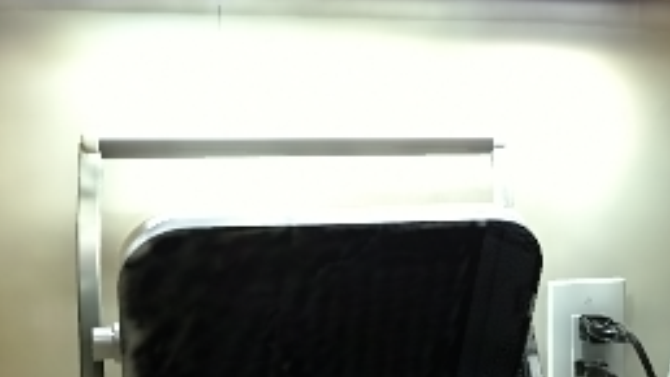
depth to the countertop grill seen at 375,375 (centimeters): 65
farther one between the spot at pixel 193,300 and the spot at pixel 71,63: spot at pixel 71,63
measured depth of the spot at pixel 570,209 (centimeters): 81
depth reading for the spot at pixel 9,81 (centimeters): 73
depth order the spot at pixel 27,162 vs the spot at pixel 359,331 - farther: spot at pixel 27,162
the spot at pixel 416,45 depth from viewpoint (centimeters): 79
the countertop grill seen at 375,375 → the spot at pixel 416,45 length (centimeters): 29
